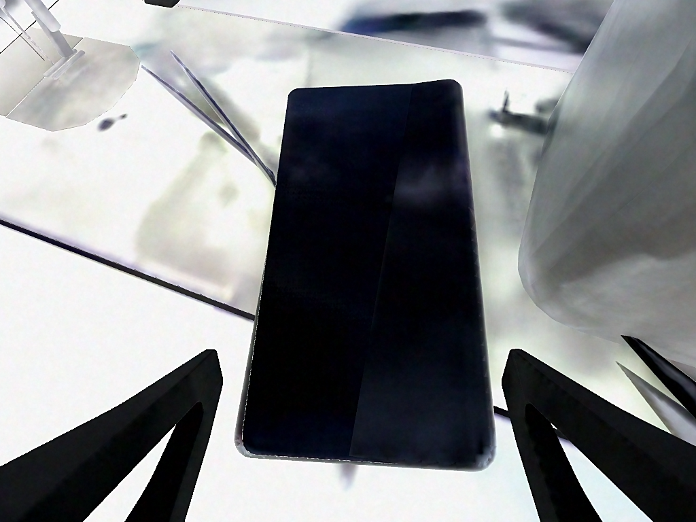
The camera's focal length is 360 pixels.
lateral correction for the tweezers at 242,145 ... Left.
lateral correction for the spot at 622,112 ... Right.
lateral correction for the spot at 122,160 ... Left.
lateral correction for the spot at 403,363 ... Right.
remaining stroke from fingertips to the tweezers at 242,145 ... 10.3 centimetres.
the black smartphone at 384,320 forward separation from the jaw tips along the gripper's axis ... 2.6 centimetres.
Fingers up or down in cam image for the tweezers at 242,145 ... Up.
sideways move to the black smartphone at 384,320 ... Right 0.9 centimetres.
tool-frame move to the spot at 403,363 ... Right 1.5 centimetres / down 1.2 centimetres / forward 1.3 centimetres.
